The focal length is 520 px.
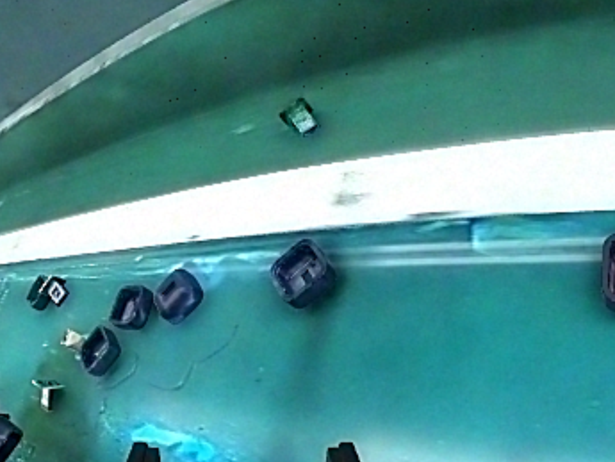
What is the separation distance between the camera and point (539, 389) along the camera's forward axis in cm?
18.9

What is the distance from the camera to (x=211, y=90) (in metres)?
0.498

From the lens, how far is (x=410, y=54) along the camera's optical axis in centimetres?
35.6

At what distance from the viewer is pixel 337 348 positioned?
0.252 metres

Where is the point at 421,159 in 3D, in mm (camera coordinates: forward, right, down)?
(285, 64, -41)

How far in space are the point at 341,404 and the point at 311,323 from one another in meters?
0.051

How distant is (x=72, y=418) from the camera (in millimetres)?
337

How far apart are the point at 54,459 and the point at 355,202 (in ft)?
0.932

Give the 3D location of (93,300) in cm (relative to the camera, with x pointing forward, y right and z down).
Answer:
(40.4, -17.9, 5.7)

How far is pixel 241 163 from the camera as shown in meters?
0.395

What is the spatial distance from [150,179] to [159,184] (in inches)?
0.86

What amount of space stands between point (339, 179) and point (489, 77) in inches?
4.57

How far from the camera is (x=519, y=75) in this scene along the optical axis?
11.40 inches

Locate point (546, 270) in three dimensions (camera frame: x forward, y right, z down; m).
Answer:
(0.214, 0.107, 0.015)

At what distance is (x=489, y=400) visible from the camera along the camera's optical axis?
0.198m

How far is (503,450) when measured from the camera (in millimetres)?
182
